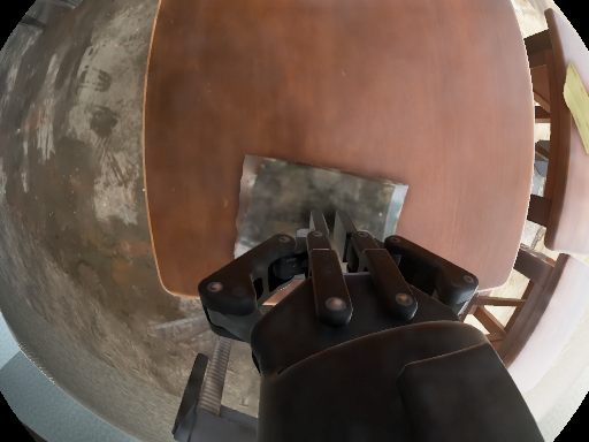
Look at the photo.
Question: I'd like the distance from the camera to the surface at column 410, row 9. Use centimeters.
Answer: It's 12.8 cm away.

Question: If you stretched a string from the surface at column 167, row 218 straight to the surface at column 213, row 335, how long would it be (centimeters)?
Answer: That's roughly 80.5 cm.

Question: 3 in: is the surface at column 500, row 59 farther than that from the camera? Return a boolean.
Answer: true

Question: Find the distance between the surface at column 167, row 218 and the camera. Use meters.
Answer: The surface at column 167, row 218 sits about 0.181 m away.

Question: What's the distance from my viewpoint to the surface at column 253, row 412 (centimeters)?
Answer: The camera is 97.3 cm from the surface at column 253, row 412.

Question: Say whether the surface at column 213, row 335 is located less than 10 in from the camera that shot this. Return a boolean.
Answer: false

